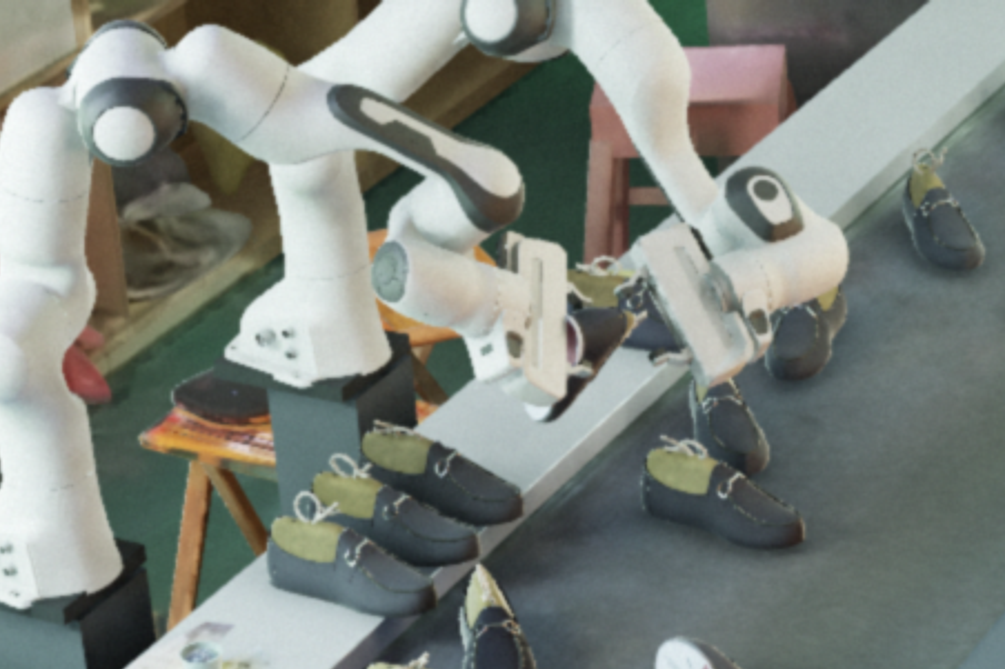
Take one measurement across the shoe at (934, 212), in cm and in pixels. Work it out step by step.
Physical size ≈ 8.0 cm
Opposite edges: (907, 223), (958, 204)
Apparent size = √((958 − 907)² + (223 − 204)²) = 54 px
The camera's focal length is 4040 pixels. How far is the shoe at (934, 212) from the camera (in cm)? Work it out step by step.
Depth = focal length × physical size / apparent size = 4040 × 8.0 / 54 = 598.5 cm
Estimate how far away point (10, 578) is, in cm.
485.0
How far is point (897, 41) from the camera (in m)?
6.242
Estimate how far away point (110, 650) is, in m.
4.884
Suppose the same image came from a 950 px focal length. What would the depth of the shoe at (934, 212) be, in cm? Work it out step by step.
Depth = focal length × physical size / apparent size = 950 × 8.0 / 54 = 140.7 cm
